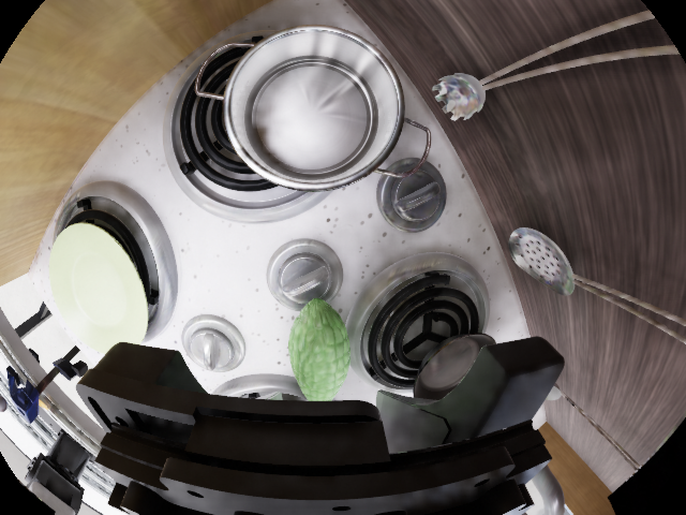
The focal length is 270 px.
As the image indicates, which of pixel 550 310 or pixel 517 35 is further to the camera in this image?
pixel 550 310

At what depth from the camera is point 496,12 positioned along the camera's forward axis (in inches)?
2.50

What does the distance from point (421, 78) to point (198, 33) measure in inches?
5.79

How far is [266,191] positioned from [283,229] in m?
0.027

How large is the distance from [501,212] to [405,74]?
119 mm

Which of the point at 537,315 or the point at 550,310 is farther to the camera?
the point at 537,315

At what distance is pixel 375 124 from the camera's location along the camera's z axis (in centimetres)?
14.1

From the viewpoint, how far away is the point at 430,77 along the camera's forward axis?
136 mm

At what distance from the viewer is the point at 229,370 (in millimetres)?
187

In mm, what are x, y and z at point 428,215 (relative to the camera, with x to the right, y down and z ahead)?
(56, -28, 172)

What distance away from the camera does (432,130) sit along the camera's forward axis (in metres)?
0.167

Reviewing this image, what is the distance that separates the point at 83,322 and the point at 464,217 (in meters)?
0.307

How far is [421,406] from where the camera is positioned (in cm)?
8.2

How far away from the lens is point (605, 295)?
0.087m

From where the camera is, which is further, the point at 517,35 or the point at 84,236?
the point at 84,236

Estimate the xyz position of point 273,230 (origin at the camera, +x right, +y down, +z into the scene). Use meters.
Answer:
(-0.044, -0.017, 0.169)

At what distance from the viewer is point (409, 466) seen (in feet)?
0.106
